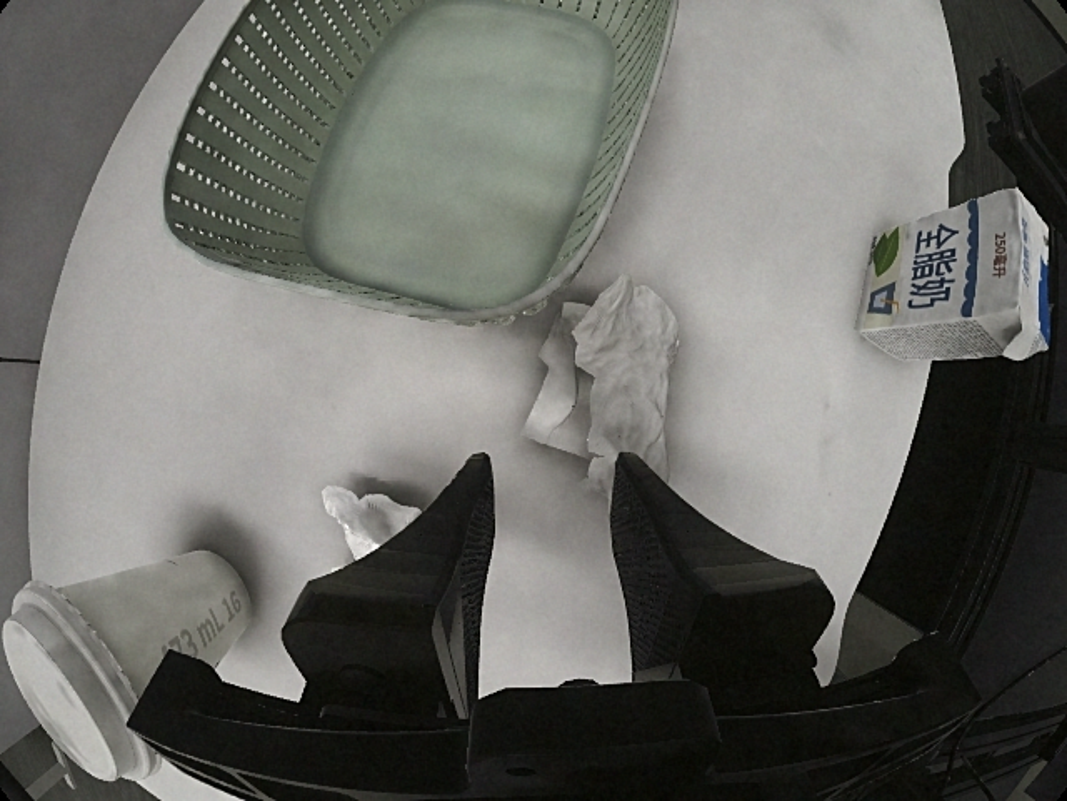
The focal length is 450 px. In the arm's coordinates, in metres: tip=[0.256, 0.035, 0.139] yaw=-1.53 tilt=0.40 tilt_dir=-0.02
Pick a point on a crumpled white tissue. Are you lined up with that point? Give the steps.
Crumpled white tissue: pixel (622, 409)
Where the gripper would land: (543, 445)
Offset right in the image ≈ 0.031 m
Offset up in the image ≈ 0.017 m
Image right, in the arm's axes = (cos(yaw), sin(yaw)) = (cos(-1.53), sin(-1.53)) = (0.041, -0.999)
Image up, in the arm's axes = (-sin(yaw), cos(yaw)) = (0.999, 0.041)
Move = offset right × image right + offset up × image up = 0.031 × (0.041, -0.999) + 0.017 × (0.999, 0.041) = (0.018, -0.030) m
Target = tip + move = (0.256, 0.035) + (0.018, -0.030) = (0.274, 0.005) m
Distance to move = √(0.018² + (-0.030)²) = 0.035 m
Lined up (within 0.02 m)? 0.035 ≥ 0.02, so no
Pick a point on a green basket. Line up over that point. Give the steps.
Green basket: pixel (515, 162)
Where the gripper would land: (543, 445)
Offset right in the image ≈ -0.012 m
Offset up in the image ≈ 0.133 m
Image right, in the arm's axes = (cos(yaw), sin(yaw)) = (cos(-1.53), sin(-1.53)) = (0.041, -0.999)
Image up, in the arm's axes = (-sin(yaw), cos(yaw)) = (0.999, 0.041)
Move = offset right × image right + offset up × image up = -0.012 × (0.041, -0.999) + 0.133 × (0.999, 0.041) = (0.132, 0.017) m
Target = tip + move = (0.256, 0.035) + (0.132, 0.017) = (0.388, 0.052) m
Distance to move = √(0.132² + 0.017²) = 0.133 m
Lined up before moving (within 0.02 m)? 0.133 ≥ 0.02, so no
